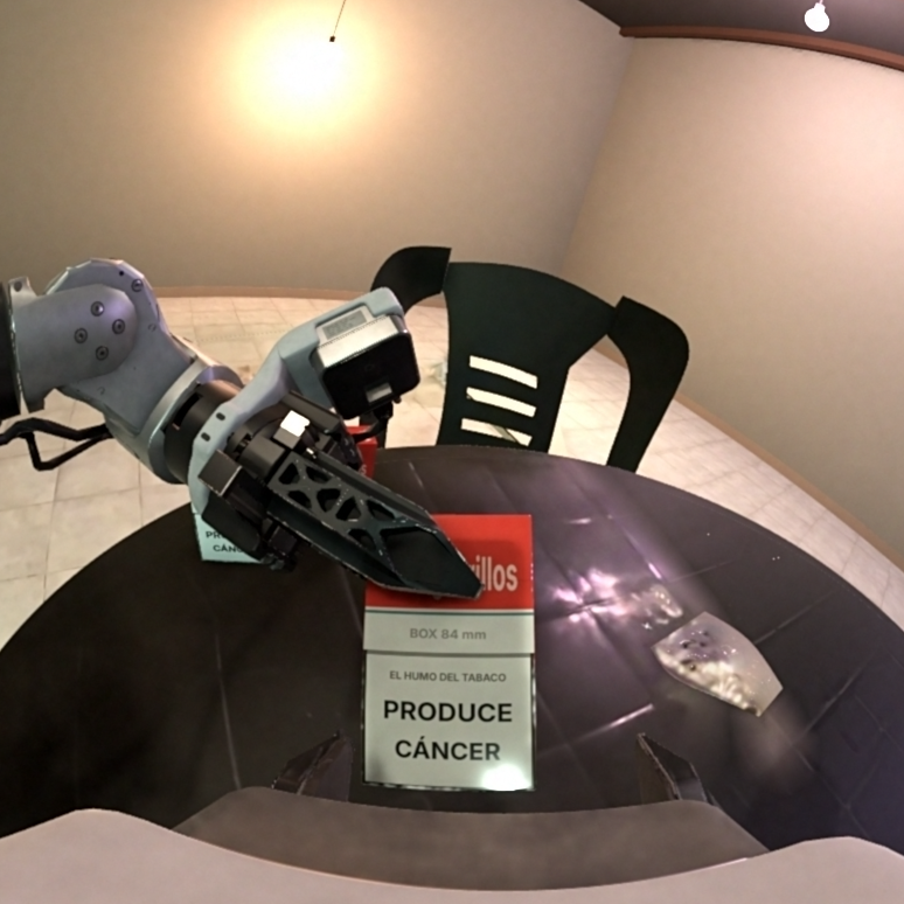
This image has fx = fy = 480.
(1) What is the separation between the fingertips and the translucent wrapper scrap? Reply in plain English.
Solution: Close to 30.4 cm.
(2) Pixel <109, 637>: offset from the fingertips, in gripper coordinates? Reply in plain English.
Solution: You'd move 23.9 cm left, 5.1 cm down and 8.7 cm forward.
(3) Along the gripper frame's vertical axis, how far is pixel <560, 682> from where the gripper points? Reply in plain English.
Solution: The up/down move of the end effector in its own frame that lines it up with pixel <560, 682> is 11.0 cm down.
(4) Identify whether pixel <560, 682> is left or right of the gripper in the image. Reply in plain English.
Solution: I'm going with right.
